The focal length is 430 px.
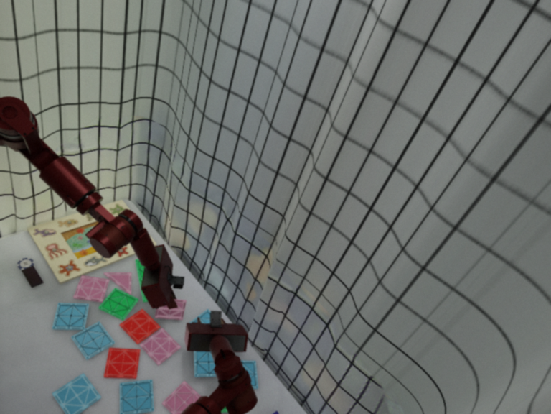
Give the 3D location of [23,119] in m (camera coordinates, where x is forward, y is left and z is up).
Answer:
(0.798, 0.464, 0.160)

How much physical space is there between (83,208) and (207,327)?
0.405 meters

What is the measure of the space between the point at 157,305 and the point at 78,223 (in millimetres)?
465

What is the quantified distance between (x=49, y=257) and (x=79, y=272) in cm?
9.6

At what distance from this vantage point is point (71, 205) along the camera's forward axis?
2.993 ft

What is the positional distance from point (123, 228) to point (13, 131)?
27.3cm

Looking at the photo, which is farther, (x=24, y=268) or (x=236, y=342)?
(x=24, y=268)

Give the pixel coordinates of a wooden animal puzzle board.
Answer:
(69,238)

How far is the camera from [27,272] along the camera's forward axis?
116.4 cm

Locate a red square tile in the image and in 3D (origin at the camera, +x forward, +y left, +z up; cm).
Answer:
(147, 326), at (114.7, 33.8, -31.6)

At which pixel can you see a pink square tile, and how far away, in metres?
[178,310], 1.161 metres

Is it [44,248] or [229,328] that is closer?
[229,328]

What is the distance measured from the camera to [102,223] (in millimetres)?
933

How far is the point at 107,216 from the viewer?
3.040 ft

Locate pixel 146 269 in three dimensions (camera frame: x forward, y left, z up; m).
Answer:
(1.048, 0.311, -0.152)

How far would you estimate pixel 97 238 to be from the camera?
0.897m

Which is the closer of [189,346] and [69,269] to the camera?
[189,346]

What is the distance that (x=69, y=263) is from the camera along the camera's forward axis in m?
1.217

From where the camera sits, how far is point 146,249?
0.999 meters

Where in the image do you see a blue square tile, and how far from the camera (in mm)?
(138, 399), 1009 mm

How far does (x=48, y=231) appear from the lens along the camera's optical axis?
127.0 cm
